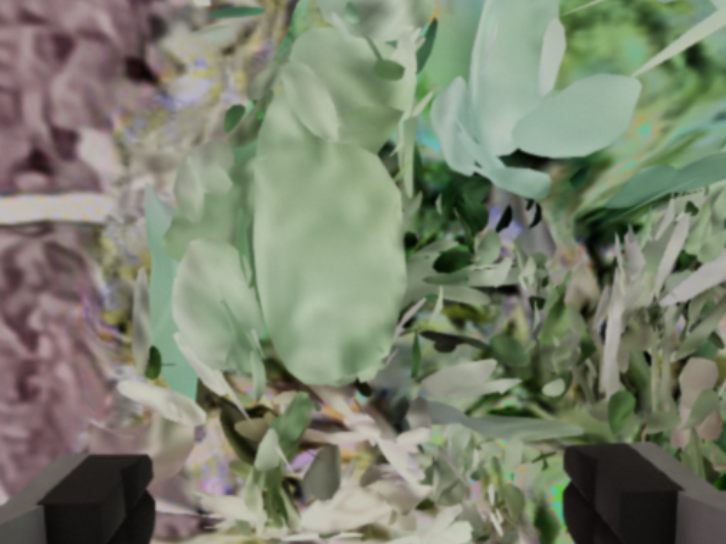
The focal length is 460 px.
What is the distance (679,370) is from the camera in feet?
0.789

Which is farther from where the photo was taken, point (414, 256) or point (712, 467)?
point (712, 467)

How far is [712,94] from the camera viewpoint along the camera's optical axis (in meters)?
0.147

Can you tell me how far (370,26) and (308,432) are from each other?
16.1 centimetres

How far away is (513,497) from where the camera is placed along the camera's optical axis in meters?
0.244

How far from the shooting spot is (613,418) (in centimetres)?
18.0

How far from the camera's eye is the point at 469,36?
17.0 centimetres

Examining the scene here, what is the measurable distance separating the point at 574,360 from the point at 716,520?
0.147 m

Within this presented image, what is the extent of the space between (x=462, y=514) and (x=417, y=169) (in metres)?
0.185

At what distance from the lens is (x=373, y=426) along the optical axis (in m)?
0.200

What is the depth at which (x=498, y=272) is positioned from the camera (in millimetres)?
165

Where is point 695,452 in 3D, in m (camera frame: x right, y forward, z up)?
(0.140, 0.201, -0.076)

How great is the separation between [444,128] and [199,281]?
10.3 cm

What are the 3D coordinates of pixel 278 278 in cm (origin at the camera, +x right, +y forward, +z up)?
(-3.0, 15.9, -0.2)

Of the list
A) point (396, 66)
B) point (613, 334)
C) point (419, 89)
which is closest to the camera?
point (396, 66)

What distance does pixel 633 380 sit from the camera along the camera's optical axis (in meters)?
0.241

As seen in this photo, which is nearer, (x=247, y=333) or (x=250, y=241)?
(x=247, y=333)

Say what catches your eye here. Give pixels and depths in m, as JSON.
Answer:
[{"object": "green leaf", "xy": [351, 210], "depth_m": 0.161}]
